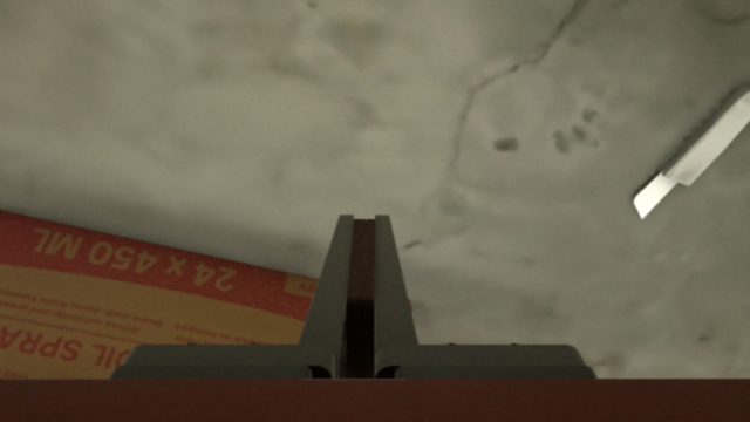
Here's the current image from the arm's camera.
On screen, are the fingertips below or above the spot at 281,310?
Above
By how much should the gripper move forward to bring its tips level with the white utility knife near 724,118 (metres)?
0.344 metres
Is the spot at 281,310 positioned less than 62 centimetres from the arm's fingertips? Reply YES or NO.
YES
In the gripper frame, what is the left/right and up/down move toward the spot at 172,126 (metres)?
Left by 0.139 metres, then down by 0.026 metres
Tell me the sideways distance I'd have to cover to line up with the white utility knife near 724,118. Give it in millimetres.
Right by 234 millimetres
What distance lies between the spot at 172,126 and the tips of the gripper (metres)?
0.401 metres
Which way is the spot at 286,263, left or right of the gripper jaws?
Left
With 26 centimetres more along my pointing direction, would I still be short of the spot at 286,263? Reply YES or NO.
YES
